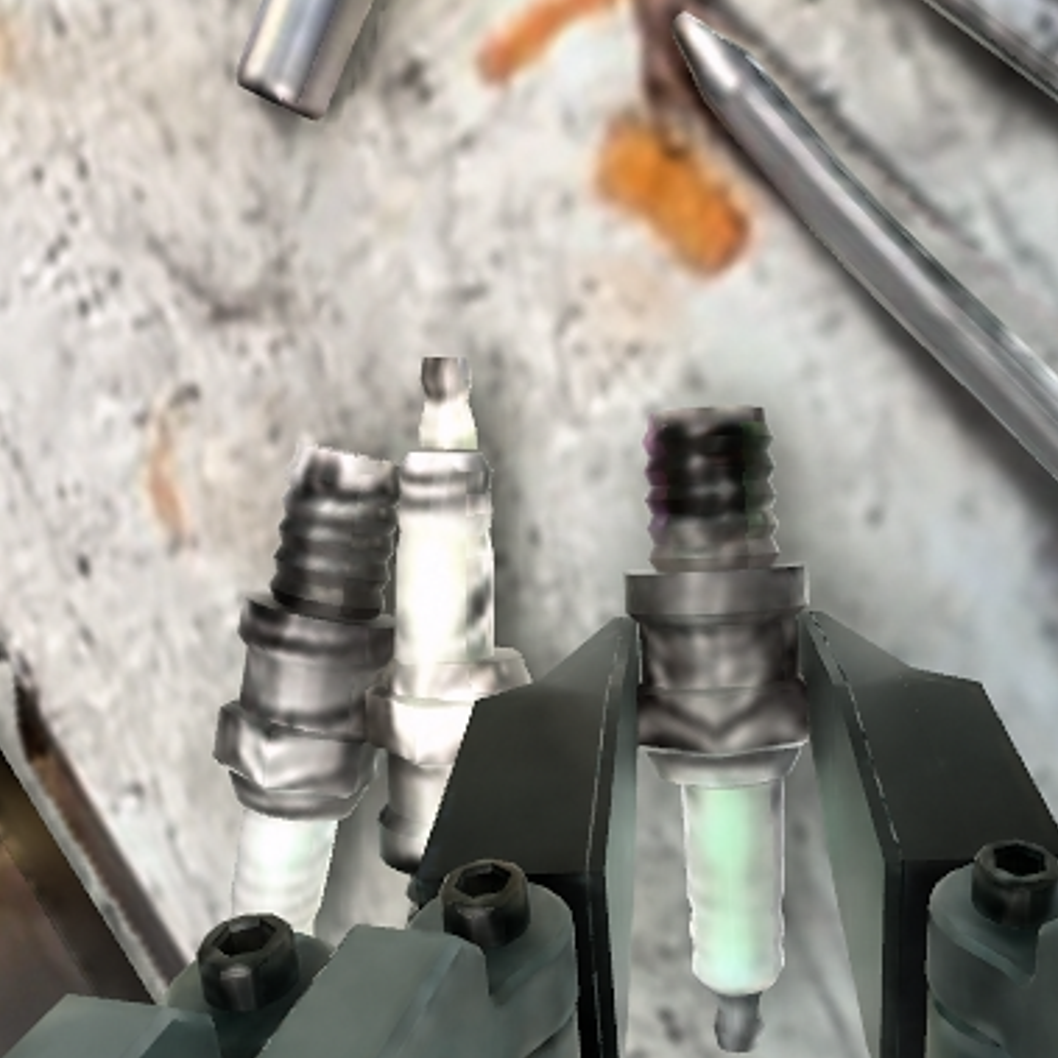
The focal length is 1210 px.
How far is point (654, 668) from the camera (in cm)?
13.0
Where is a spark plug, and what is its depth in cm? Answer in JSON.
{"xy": [710, 710], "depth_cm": 12.4}
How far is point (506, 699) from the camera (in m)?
0.103
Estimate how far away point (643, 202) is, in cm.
14.0
